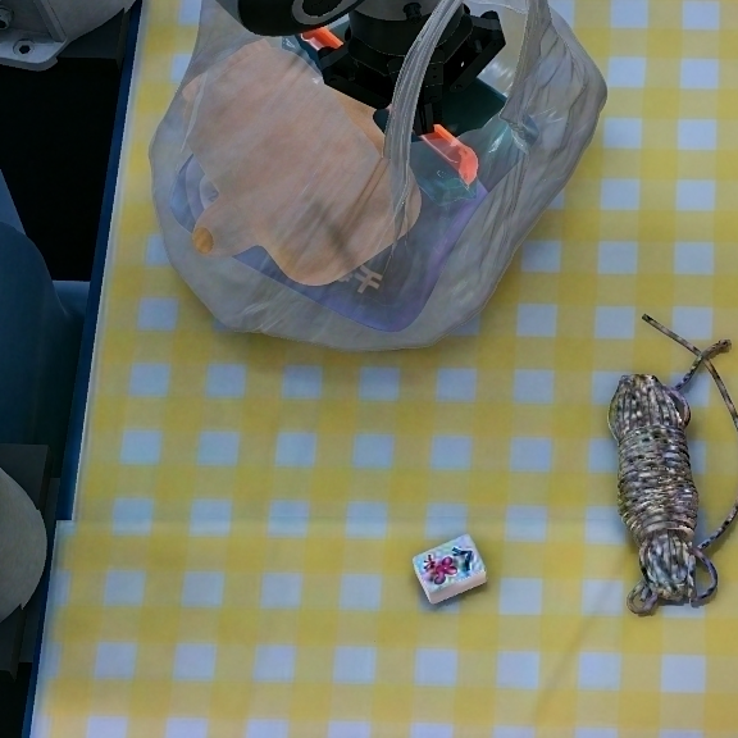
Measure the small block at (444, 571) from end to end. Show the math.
Physical size ≈ 4.4 cm
Edges: (420, 582), (480, 556)
Size in pixels = √((480 - 420)² + (582 - 556)²) = 65 px
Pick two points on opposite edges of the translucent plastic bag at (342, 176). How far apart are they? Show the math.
Physical size ≈ 30.0 cm
Edges: (151, 176), (571, 176)
Size in pixels = 571 - 151 = 420 px
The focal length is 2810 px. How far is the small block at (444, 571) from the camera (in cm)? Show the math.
Distance from the camera = focal length × physical size / size in pixels = 2810 × 4.4 / 65 = 190.2 cm
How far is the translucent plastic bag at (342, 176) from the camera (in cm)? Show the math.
Distance from the camera = focal length × physical size / size in pixels = 2810 × 30.0 / 420 = 200.7 cm
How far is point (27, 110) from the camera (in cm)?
221.5
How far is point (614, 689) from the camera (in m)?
1.859
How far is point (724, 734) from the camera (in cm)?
183.9
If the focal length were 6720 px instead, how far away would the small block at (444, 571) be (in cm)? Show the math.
Distance from the camera = focal length × physical size / size in pixels = 6720 × 4.4 / 65 = 454.9 cm
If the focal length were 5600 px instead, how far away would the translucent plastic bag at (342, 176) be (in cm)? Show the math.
Distance from the camera = focal length × physical size / size in pixels = 5600 × 30.0 / 420 = 400.0 cm
